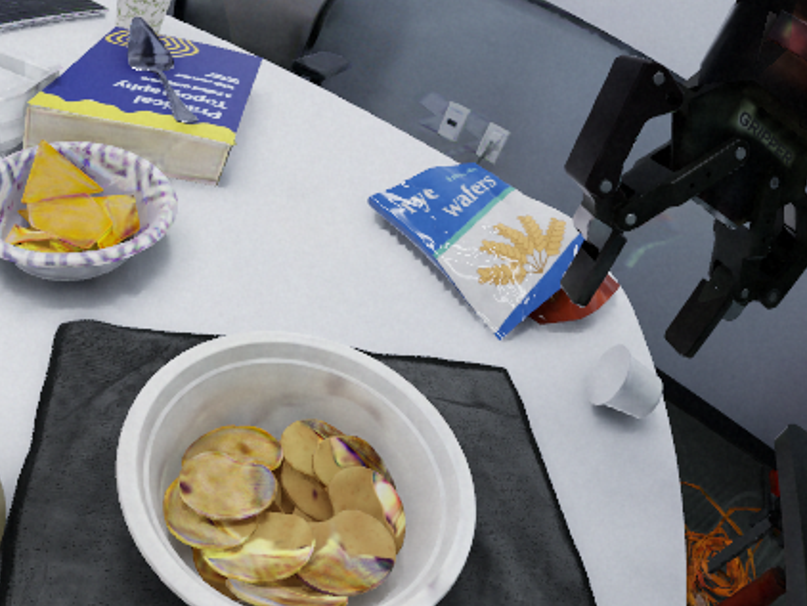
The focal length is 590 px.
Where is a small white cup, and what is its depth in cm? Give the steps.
Location: (610, 381)
Edge pixels: (617, 409), (634, 358)
Span in the image = √((634 − 617)² + (409 − 358)²) = 54 px
Real span ≈ 4.1 cm
Distance from the camera = focal length × real span / span in the image = 590 × 4.1 / 54 = 44.8 cm
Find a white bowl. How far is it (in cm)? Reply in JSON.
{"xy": [236, 389], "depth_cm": 28.0}
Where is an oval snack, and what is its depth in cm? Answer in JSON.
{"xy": [215, 492], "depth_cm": 24.1}
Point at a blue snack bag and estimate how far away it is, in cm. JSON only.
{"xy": [452, 224], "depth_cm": 50.0}
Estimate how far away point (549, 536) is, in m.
0.337
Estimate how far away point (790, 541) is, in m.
0.287
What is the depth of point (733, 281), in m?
0.252
